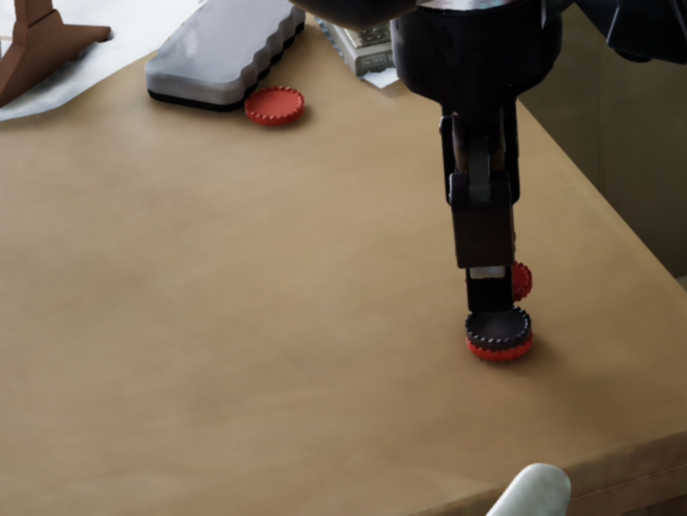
Relative to the camera, the brown game rack near (41, 25) sits at a depth of 1.8m.
Measured from the camera, the red disc near (282, 105) is 1.8m away.
Seen from the camera, the small dark disc near (507, 333) lies at a depth of 1.6m.
From the viewpoint of this photo, pixel (231, 434) is 1.6m away.
